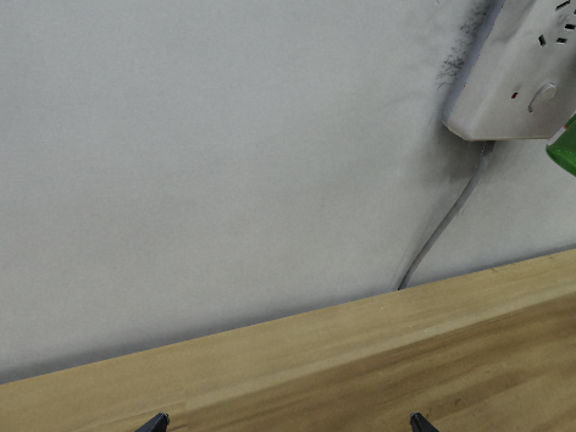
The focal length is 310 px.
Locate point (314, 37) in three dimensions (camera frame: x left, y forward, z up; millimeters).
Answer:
(-13, 147, 87)

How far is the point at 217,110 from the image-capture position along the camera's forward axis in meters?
0.159

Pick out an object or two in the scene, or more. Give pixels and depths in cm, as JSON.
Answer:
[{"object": "power strip cord", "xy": [408, 275], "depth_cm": 31.4}]

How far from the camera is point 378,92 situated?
175mm

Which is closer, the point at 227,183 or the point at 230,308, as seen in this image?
the point at 227,183

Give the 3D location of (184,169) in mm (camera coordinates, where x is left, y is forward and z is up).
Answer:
(57, 176, 26)

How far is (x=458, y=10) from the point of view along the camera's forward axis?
0.156 meters

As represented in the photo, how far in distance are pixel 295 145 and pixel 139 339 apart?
0.210 meters

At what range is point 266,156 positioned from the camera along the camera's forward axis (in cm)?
18.4

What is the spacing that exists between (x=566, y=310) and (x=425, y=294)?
0.159 m

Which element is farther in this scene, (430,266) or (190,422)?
(430,266)

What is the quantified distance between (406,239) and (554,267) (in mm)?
234

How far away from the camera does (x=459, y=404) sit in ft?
0.769

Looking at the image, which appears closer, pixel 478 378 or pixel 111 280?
pixel 111 280

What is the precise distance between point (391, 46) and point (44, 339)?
0.983 ft

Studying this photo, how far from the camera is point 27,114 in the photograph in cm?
14.0

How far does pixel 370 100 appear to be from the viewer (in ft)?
0.583

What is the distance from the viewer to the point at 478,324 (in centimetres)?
29.0
